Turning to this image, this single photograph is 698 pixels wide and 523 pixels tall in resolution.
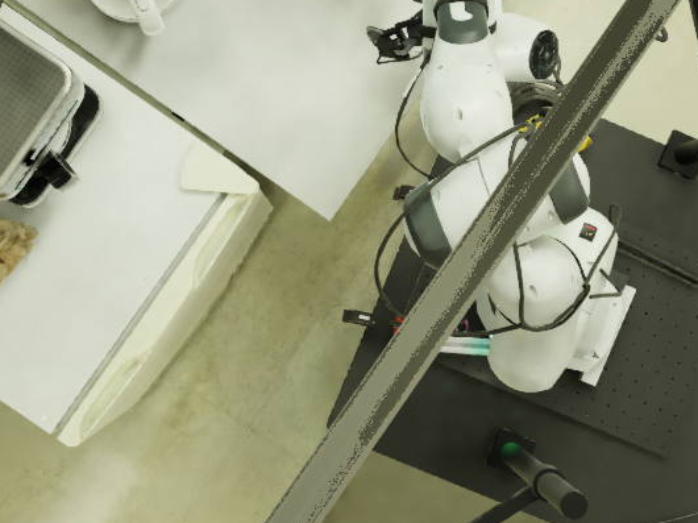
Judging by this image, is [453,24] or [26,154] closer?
[453,24]

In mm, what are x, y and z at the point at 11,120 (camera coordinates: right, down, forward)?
(-431, -180, 2332)

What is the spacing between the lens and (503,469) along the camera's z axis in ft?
8.906

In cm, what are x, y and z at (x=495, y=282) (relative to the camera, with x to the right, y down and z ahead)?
(17.0, 2.5, 208.0)

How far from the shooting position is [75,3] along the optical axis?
2.827 meters

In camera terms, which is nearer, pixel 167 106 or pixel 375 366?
pixel 375 366

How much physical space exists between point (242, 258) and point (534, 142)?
260.0cm

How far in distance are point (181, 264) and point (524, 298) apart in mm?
775

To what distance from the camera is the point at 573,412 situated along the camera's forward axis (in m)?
2.726

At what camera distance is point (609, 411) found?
8.948ft

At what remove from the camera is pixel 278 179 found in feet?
9.293

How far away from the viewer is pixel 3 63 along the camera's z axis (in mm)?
2332

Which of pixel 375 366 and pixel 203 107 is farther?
pixel 203 107

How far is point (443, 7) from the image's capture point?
2241 mm

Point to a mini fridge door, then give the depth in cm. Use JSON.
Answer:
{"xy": [127, 376], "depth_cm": 272.7}

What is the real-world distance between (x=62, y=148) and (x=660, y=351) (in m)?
0.942

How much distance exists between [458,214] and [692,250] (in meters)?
0.818

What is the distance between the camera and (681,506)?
2742 mm
